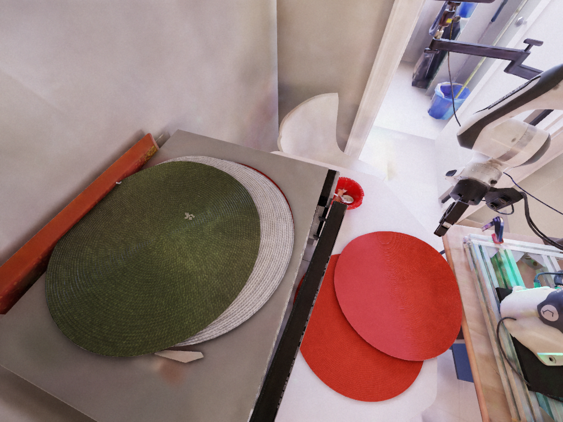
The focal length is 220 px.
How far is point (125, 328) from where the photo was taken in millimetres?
329

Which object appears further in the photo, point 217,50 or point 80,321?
point 217,50

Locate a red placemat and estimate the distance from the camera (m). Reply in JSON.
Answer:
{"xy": [386, 261], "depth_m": 0.703}

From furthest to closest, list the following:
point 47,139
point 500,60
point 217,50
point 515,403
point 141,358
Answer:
1. point 500,60
2. point 217,50
3. point 515,403
4. point 47,139
5. point 141,358

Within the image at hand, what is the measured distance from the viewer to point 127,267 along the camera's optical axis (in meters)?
0.379

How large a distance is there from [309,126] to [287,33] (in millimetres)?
435

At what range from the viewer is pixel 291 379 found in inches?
21.53

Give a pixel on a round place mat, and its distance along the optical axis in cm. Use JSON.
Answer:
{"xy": [288, 241], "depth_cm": 41.1}

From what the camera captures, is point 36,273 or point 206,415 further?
point 36,273

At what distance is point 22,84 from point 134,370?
47.1 centimetres

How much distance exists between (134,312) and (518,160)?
89.1 cm

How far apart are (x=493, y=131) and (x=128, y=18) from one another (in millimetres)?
864

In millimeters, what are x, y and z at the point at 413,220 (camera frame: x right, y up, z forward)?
(482, -33, 788)

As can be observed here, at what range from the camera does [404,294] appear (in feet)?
2.126

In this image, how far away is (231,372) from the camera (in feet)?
1.024

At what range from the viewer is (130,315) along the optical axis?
1.114 ft

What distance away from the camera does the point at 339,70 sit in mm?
1078

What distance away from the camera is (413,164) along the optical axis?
6.247ft

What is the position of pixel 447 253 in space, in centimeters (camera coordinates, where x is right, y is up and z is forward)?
(56.4, -14.5, 73.2)
